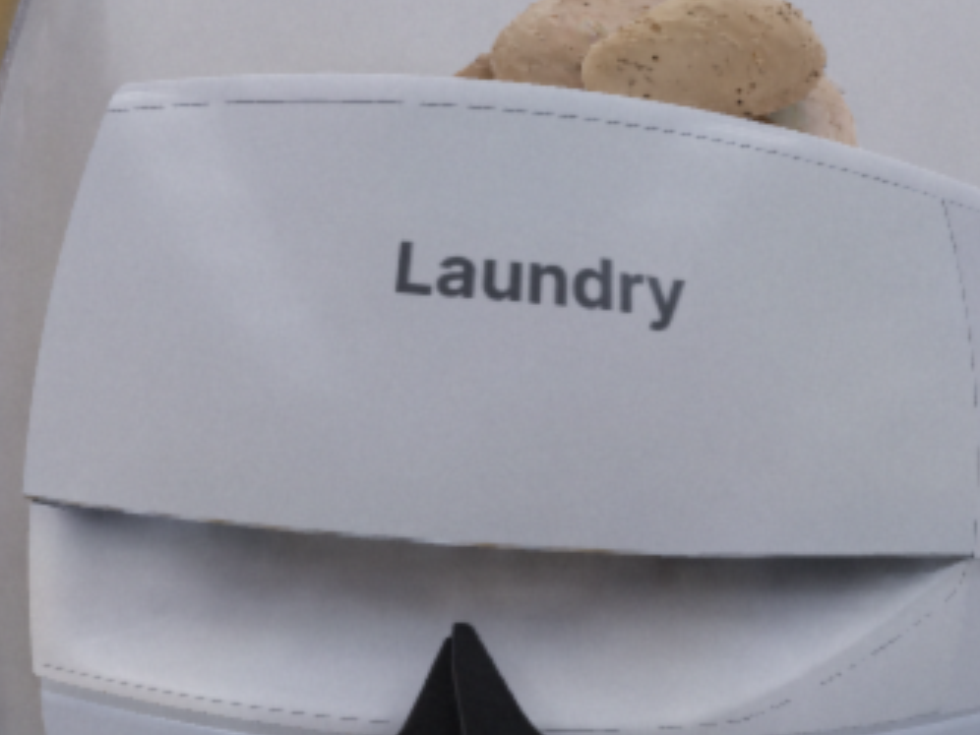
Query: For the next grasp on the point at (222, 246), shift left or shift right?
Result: Left.
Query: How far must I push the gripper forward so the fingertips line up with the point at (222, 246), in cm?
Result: 3.6 cm.
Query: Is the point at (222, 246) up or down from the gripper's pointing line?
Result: Up.
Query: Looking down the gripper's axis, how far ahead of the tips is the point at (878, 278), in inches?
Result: 1.5 in.
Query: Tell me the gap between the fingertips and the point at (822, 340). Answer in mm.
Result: 92 mm.
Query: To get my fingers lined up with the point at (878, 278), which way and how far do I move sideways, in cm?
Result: Right: 9.0 cm.
